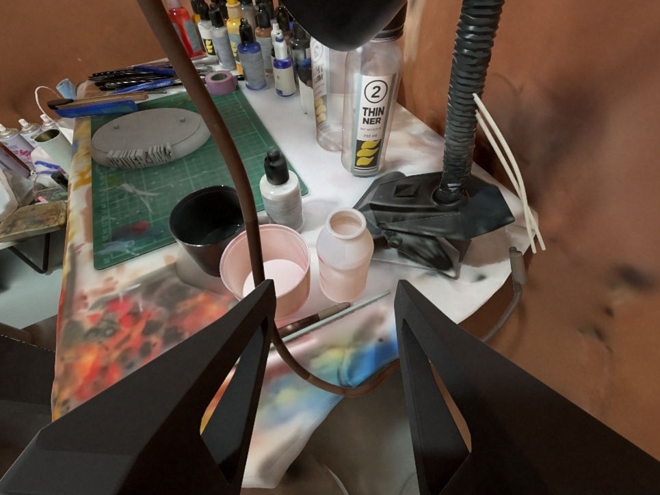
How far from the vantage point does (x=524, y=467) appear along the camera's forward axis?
0.041 metres

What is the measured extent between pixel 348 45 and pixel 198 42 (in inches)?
19.55

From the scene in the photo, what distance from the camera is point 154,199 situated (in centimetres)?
30.3

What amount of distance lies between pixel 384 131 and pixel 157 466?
0.953ft

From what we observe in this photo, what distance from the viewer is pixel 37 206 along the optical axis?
0.904 metres

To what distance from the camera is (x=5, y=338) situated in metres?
0.447

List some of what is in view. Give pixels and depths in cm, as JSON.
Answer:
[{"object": "black desk lamp", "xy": [440, 206], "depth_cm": 20.6}, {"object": "small plastic bottle", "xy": [354, 248], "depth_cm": 17.9}, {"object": "blue paint bottle", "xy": [247, 64], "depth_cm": 40.8}, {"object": "clear bottle", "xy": [371, 91], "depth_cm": 24.2}]

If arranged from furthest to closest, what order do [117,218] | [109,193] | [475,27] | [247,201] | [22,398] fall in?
[22,398]
[109,193]
[117,218]
[475,27]
[247,201]

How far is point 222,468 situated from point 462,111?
184mm

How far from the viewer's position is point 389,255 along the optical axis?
0.258 metres

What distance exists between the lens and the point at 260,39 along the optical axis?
1.419ft

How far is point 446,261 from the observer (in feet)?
0.763

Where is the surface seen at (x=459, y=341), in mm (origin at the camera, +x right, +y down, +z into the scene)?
(31, 22, 67)

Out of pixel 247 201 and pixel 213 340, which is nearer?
pixel 213 340

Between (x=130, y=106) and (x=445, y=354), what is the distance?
1.657ft

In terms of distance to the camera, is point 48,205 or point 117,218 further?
point 48,205

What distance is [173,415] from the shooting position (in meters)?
0.048

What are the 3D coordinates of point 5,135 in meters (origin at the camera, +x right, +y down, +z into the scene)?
(-1.094, -0.378, 0.913)
